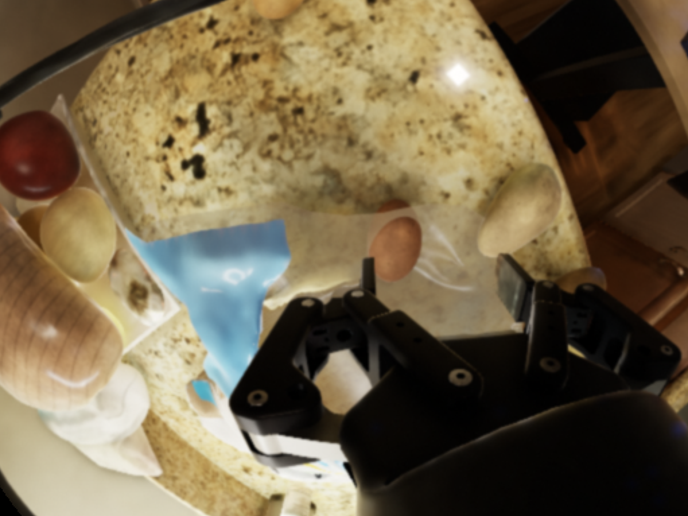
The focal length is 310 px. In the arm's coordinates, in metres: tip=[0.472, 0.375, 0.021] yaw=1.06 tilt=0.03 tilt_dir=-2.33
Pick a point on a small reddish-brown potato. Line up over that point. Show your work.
Small reddish-brown potato: pixel (395, 244)
Going straight down, the gripper lands at: (421, 231)
Offset right in the image ≈ -0.021 m
Offset up in the image ≈ -0.004 m
Image right, in the arm's axes = (cos(yaw), sin(yaw)) = (cos(1.06), sin(1.06)) = (0.489, 0.872)
Image up, in the arm's axes = (-sin(yaw), cos(yaw)) = (-0.872, 0.489)
Move = offset right × image right + offset up × image up = -0.021 × (0.489, 0.872) + (-0.004) × (-0.872, 0.489) = (-0.007, -0.020) m
New position = tip + move = (0.472, 0.375) + (-0.007, -0.020) = (0.465, 0.355) m
Distance to move = √((-0.007)² + (-0.020)²) = 0.021 m
Lined up to begin with (within 0.02 m)? 0.021 ≥ 0.02, so no
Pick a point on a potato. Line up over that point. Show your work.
Potato: pixel (524, 214)
Going straight down, the gripper lands at: (421, 231)
Offset right in the image ≈ 0.069 m
Offset up in the image ≈ 0.019 m
Image right, in the arm's axes = (cos(yaw), sin(yaw)) = (cos(1.06), sin(1.06)) = (0.489, 0.872)
Image up, in the arm's axes = (-sin(yaw), cos(yaw)) = (-0.872, 0.489)
Move = offset right × image right + offset up × image up = 0.069 × (0.489, 0.872) + 0.019 × (-0.872, 0.489) = (0.017, 0.069) m
New position = tip + move = (0.472, 0.375) + (0.017, 0.069) = (0.489, 0.444) m
Distance to move = √(0.017² + 0.069²) = 0.071 m
Lined up to begin with (within 0.02 m)? 0.071 ≥ 0.02, so no
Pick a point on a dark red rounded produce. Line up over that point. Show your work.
Dark red rounded produce: pixel (32, 170)
Going straight down, the gripper lands at: (421, 231)
Offset right in the image ≈ -0.333 m
Offset up in the image ≈ 0.081 m
Image right, in the arm's axes = (cos(yaw), sin(yaw)) = (cos(1.06), sin(1.06)) = (0.489, 0.872)
Image up, in the arm's axes = (-sin(yaw), cos(yaw)) = (-0.872, 0.489)
Move = offset right × image right + offset up × image up = -0.333 × (0.489, 0.872) + 0.081 × (-0.872, 0.489) = (-0.233, -0.251) m
New position = tip + move = (0.472, 0.375) + (-0.233, -0.251) = (0.239, 0.124) m
Distance to move = √((-0.233)² + (-0.251)²) = 0.342 m
Lined up to begin with (within 0.02 m)? 0.342 ≥ 0.02, so no
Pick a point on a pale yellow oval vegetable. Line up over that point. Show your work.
Pale yellow oval vegetable: pixel (86, 224)
Going straight down, the gripper lands at: (421, 231)
Offset right in the image ≈ -0.284 m
Offset up in the image ≈ 0.023 m
Image right, in the arm's axes = (cos(yaw), sin(yaw)) = (cos(1.06), sin(1.06)) = (0.489, 0.872)
Image up, in the arm's axes = (-sin(yaw), cos(yaw)) = (-0.872, 0.489)
Move = offset right × image right + offset up × image up = -0.284 × (0.489, 0.872) + 0.023 × (-0.872, 0.489) = (-0.159, -0.236) m
New position = tip + move = (0.472, 0.375) + (-0.159, -0.236) = (0.313, 0.139) m
Distance to move = √((-0.159)² + (-0.236)²) = 0.285 m
Lined up to begin with (within 0.02 m)? 0.285 ≥ 0.02, so no
